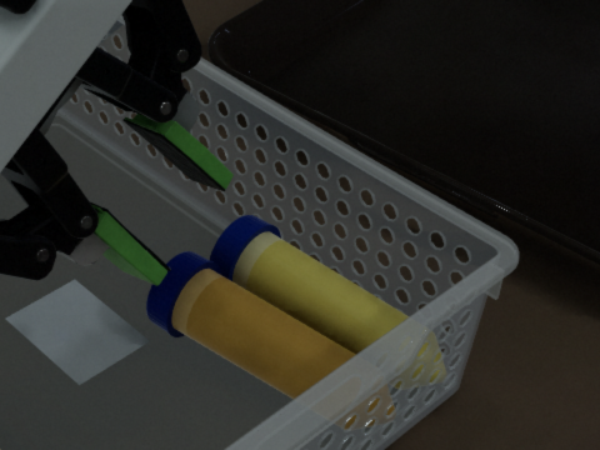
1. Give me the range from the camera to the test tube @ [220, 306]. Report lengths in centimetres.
49.9
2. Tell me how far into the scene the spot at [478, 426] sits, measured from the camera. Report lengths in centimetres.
49.8
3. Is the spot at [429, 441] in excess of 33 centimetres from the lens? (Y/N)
Y
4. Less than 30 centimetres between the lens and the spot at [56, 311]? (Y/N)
N
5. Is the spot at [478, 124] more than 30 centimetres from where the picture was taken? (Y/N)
Y
